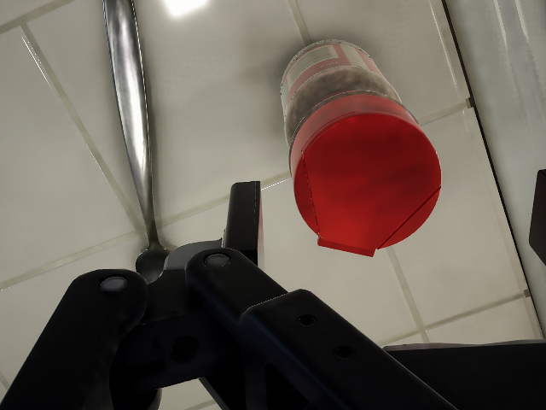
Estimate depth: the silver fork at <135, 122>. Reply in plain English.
I'd estimate 11.7 inches.
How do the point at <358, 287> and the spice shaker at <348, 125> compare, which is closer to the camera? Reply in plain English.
Going with the spice shaker at <348, 125>.
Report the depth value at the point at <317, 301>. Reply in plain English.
Depth: 4.0 inches.
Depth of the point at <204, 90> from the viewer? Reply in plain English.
Roughly 11.8 inches.
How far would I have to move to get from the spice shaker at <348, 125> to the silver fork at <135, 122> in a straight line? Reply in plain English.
Approximately 5.4 inches.
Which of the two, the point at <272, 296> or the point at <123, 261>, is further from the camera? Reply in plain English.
Looks like the point at <123, 261>.
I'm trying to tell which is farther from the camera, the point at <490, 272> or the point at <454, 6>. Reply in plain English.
The point at <490, 272> sits farther back.
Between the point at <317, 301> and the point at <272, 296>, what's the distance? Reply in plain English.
roughly 0.4 inches
